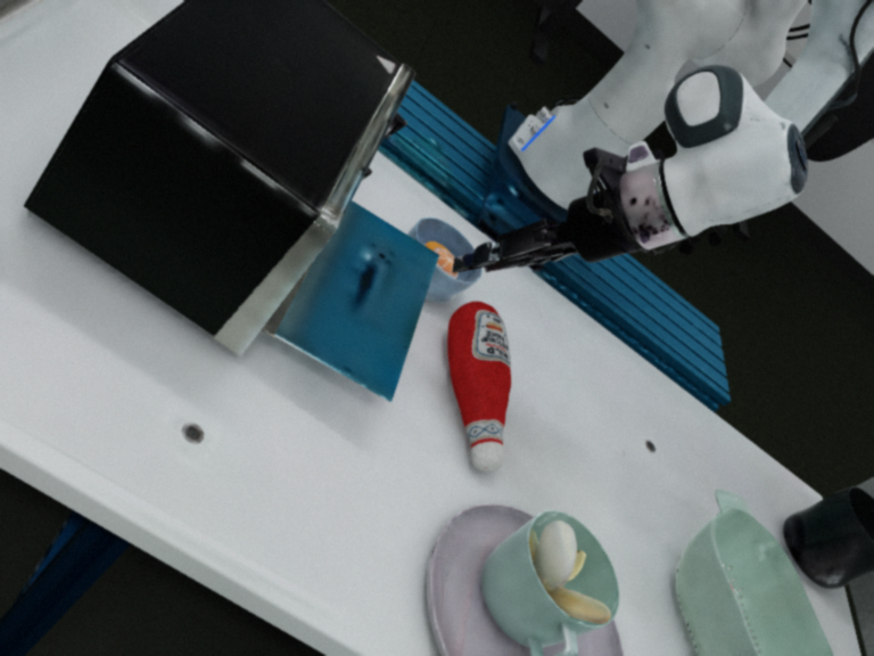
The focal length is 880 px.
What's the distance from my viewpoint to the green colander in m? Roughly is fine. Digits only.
1.06

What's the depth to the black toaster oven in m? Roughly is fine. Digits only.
0.78

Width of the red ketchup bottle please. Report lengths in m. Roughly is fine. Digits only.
0.07

